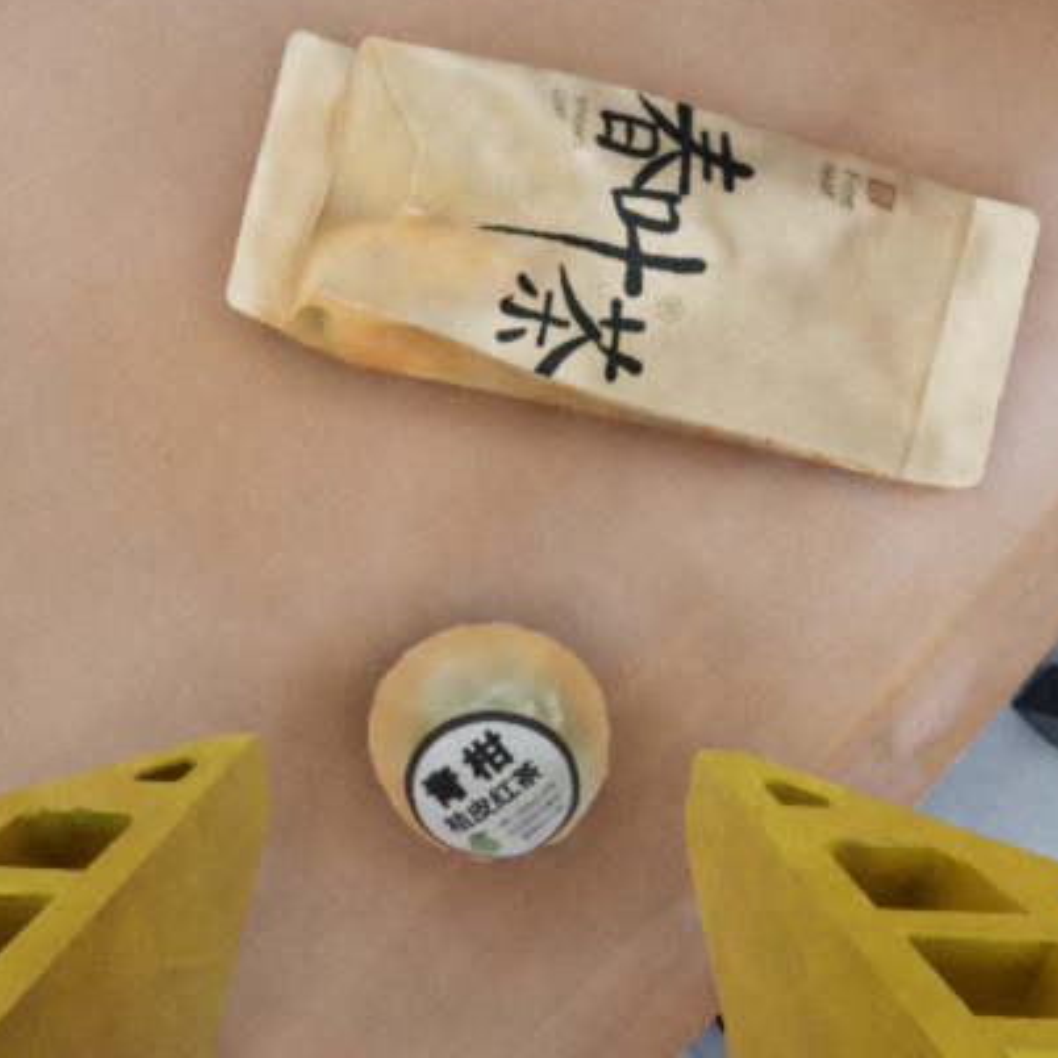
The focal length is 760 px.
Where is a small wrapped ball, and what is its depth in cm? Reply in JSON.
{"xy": [530, 727], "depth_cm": 10.3}
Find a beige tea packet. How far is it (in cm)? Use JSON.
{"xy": [919, 285], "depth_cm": 13.1}
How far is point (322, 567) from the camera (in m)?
0.140
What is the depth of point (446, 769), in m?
0.104
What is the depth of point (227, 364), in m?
0.145
